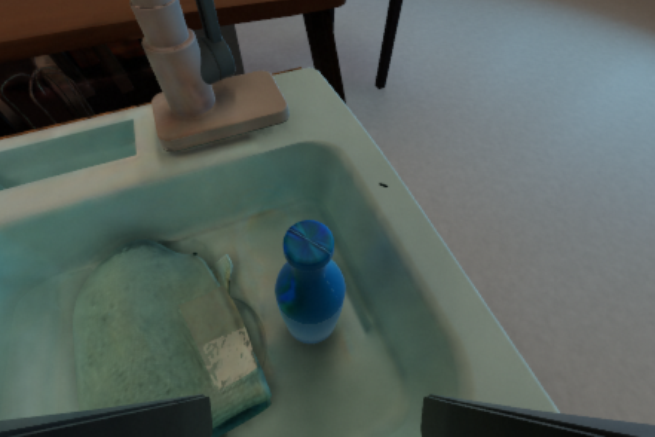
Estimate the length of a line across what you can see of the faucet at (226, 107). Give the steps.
Actual size ≈ 7.9 cm
Opposite edges: (156, 125), (282, 93)
Size in the image = √((282 - 156)² + (125 - 93)²) = 130 px
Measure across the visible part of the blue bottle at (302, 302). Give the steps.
Actual size ≈ 2.8 cm
Opposite edges: (278, 303), (342, 301)
Size in the image = √((342 - 278)² + (303 - 301)²) = 64 px
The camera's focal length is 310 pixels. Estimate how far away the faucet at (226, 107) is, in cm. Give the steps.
Depth = focal length · actual size / size in the image = 310 · 7.9 / 130 = 18.8 cm
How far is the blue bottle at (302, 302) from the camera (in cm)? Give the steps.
Depth = focal length · actual size / size in the image = 310 · 2.8 / 64 = 13.6 cm
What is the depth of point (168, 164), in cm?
18.2
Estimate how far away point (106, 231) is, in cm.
18.9
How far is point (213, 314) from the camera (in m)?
0.183
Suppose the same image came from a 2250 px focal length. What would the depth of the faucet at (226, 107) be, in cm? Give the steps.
Depth = focal length · actual size / size in the image = 2250 · 7.9 / 130 = 136.7 cm
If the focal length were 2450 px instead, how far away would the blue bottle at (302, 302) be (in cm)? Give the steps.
Depth = focal length · actual size / size in the image = 2450 · 2.8 / 64 = 107.2 cm
